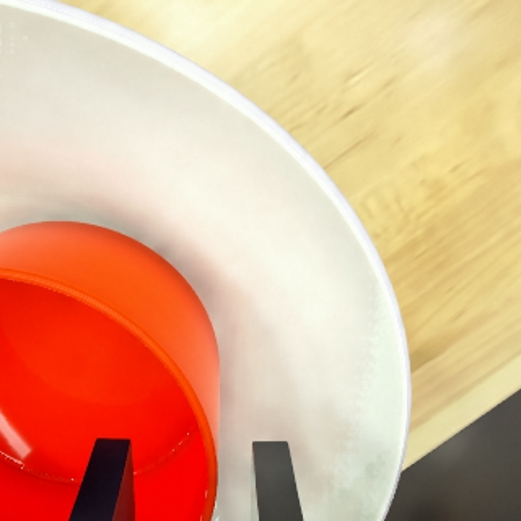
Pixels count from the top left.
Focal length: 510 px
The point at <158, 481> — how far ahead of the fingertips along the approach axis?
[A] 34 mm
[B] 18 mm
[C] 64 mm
[A]
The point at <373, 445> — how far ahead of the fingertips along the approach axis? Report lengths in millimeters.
9 mm
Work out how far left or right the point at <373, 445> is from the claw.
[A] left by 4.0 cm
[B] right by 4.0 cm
[B]
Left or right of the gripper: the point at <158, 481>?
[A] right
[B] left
[B]
